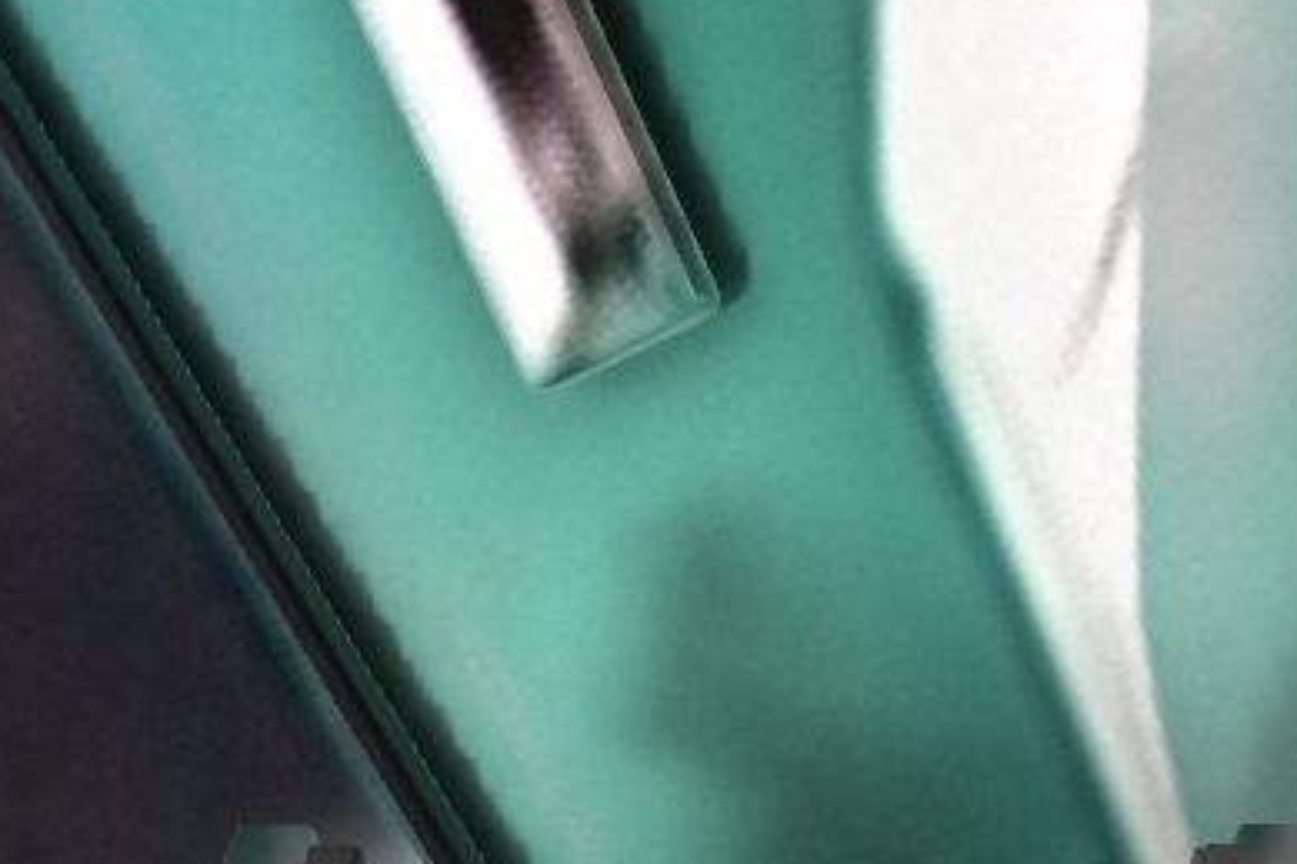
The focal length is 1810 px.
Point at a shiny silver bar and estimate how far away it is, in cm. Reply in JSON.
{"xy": [558, 231], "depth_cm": 14.2}
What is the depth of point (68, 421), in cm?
15.1
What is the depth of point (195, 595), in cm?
15.2
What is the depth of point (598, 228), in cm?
14.1
